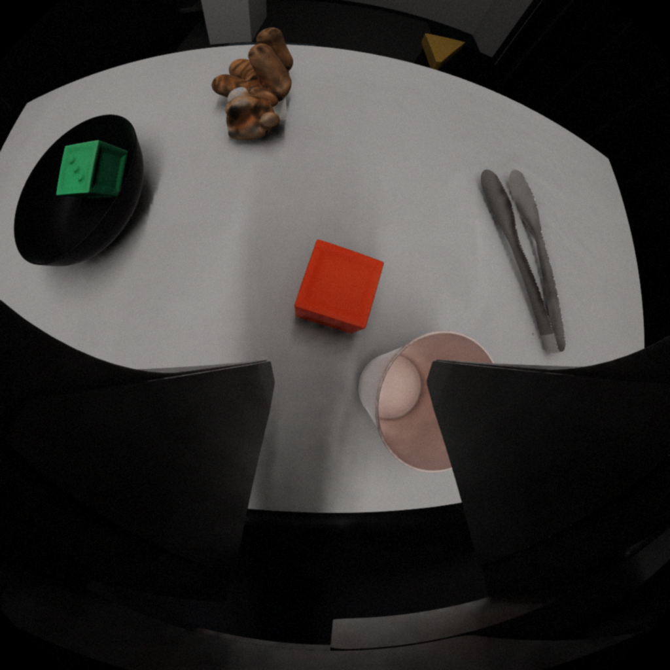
the orange-red block at 328,289 side-to-side offset from the fingertips = Left: 1.1 cm
the green block at 80,160 side relative to gripper (left/right) = Left
sideways offset of the brown striped plush toy at 267,78 from fingertips = Left: 7.6 cm
the spot at 311,318 vs the spot at 390,182 nearest fingers = The spot at 311,318
the spot at 362,385 L/R of the fingertips = Right
viewer distance to the brown striped plush toy at 267,78 = 22.0 cm
